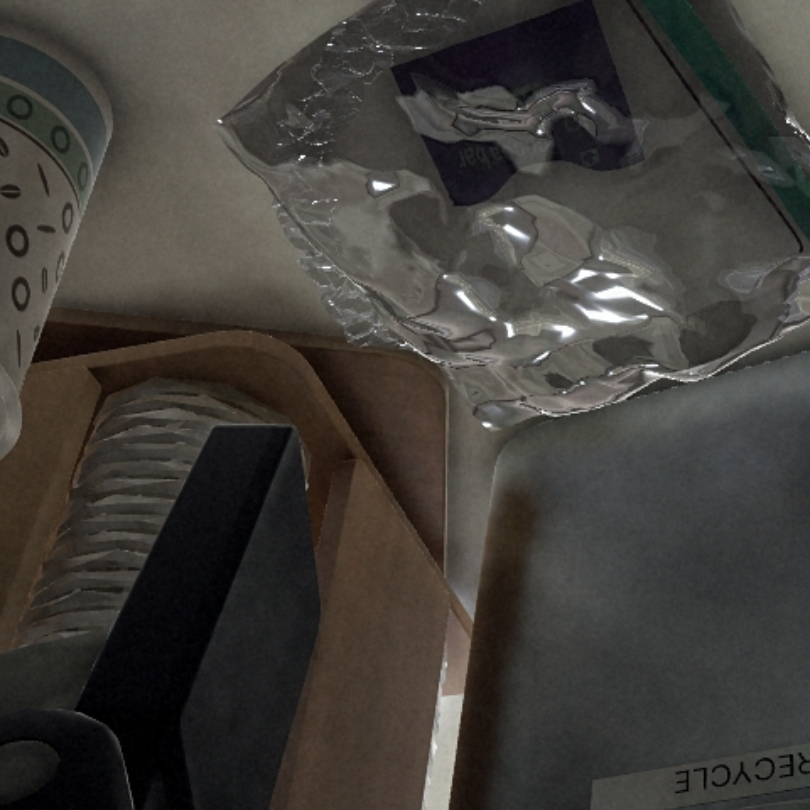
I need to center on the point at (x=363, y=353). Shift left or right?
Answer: Left
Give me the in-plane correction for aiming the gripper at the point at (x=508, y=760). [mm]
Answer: Left 33 mm, down 233 mm
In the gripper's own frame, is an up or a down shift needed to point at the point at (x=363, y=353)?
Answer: Down
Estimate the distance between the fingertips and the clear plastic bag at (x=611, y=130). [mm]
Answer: Approximately 271 mm
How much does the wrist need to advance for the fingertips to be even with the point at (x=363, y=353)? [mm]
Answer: Approximately 323 mm
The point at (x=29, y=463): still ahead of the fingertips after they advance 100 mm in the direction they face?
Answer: Yes
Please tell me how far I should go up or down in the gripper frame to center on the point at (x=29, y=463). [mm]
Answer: Down 161 mm
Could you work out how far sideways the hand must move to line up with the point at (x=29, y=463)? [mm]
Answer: Left 179 mm
